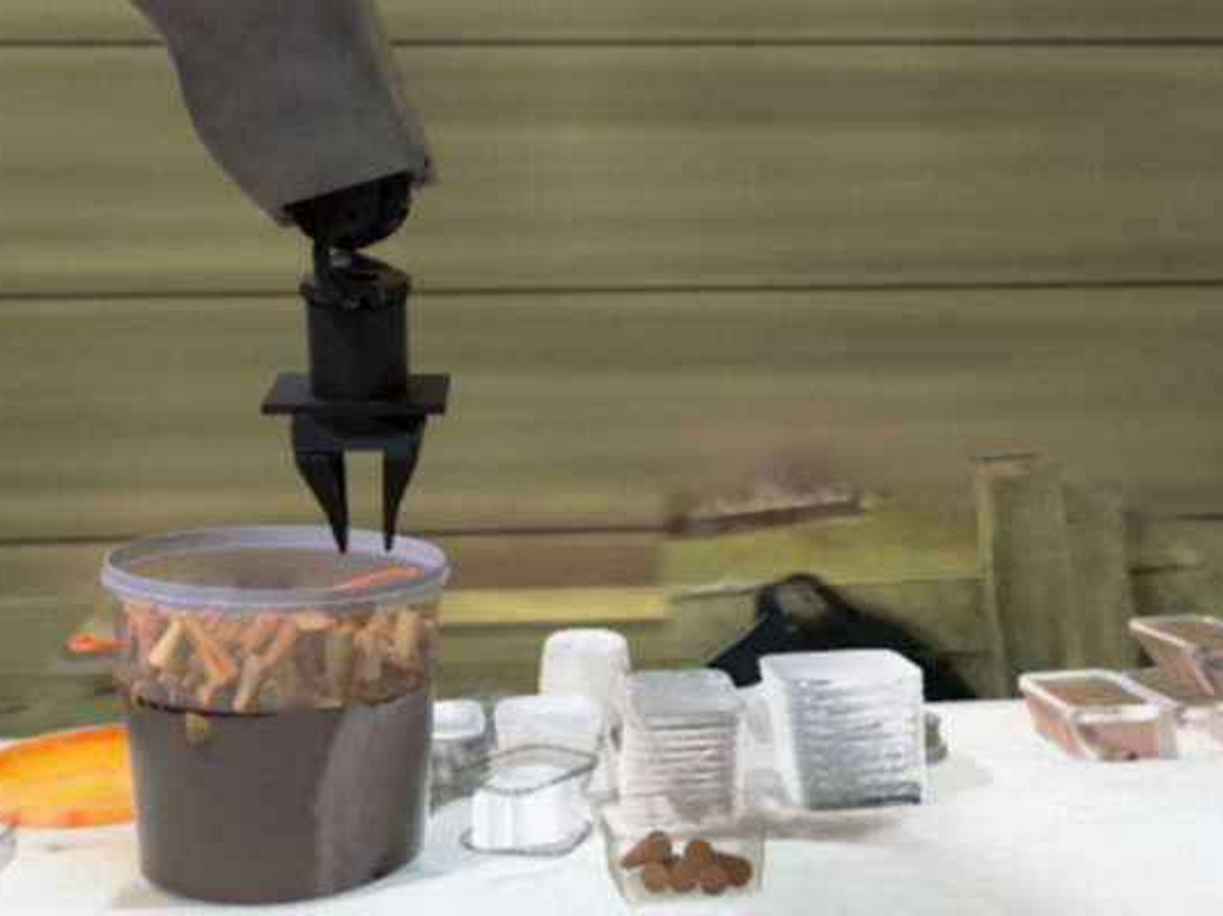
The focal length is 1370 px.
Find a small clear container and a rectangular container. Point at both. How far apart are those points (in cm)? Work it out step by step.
Small clear container: pixel (714, 839), depth ~ 75.7 cm
Rectangular container: pixel (1139, 742), depth ~ 99.8 cm
Gap across the image ~ 32.7 cm
Depth gap = 99.8 - 75.7 = 24.1 cm
Distance = sqrt(gap across the image**2 + depth gap**2) = sqrt(32.7**2 + 24.1**2) = 40.6 cm
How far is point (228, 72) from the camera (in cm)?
60.0
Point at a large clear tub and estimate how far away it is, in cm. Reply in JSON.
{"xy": [352, 758], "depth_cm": 76.4}
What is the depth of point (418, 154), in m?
0.704
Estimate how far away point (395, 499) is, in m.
0.800
